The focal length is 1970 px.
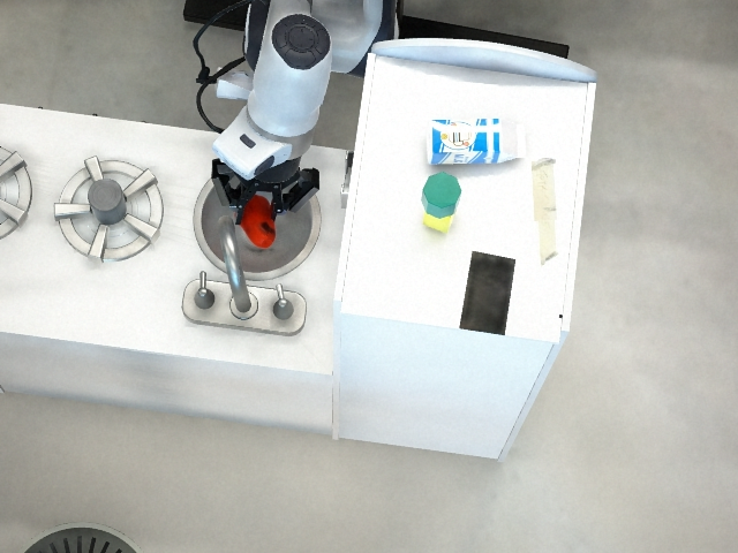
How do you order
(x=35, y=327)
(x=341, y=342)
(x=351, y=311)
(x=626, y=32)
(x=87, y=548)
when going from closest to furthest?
(x=351, y=311), (x=341, y=342), (x=35, y=327), (x=87, y=548), (x=626, y=32)

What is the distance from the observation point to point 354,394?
2.598 meters

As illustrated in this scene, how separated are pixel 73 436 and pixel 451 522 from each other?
1.873 feet

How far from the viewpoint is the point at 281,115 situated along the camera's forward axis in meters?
2.315

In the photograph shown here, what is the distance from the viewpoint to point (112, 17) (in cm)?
307.8

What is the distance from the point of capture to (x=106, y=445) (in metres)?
2.902

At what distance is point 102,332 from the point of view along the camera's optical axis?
2489mm

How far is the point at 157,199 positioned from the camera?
2.528 m

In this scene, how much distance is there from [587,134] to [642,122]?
2.970 ft

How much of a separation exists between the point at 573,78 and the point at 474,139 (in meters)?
0.148

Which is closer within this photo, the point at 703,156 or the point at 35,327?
the point at 35,327

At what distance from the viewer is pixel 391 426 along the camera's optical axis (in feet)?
9.116

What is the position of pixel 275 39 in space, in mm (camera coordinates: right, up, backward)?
(-108, 272, -2259)

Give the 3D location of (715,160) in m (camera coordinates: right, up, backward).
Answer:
(0.534, 0.179, -3.038)

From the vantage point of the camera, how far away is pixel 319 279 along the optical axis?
2.513 m

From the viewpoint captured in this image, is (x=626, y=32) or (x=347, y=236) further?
(x=626, y=32)

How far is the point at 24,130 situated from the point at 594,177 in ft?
3.027
